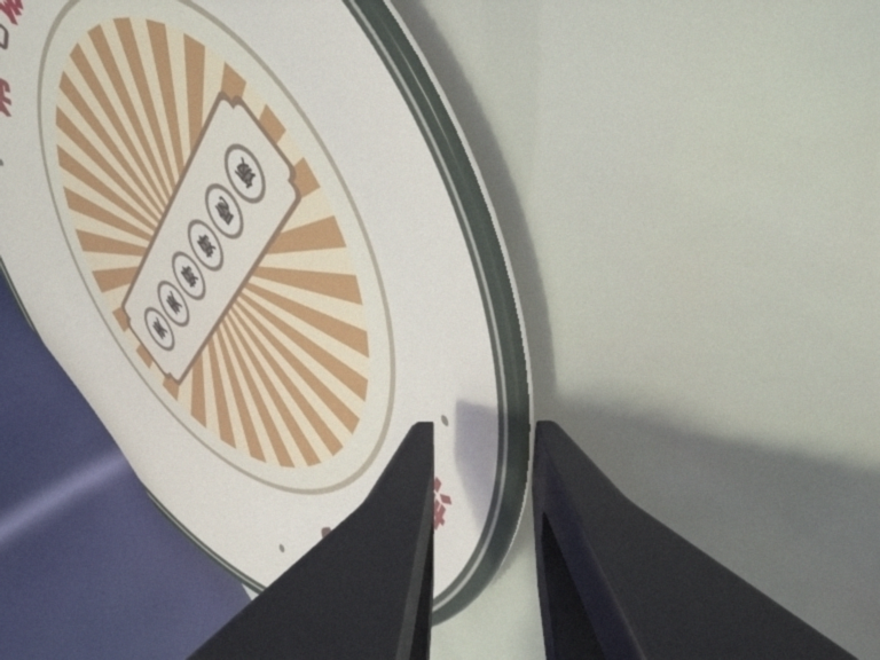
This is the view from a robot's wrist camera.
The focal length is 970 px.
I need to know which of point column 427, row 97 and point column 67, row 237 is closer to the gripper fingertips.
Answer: It's point column 427, row 97 that's closer.
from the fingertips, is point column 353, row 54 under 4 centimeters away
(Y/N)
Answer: N.
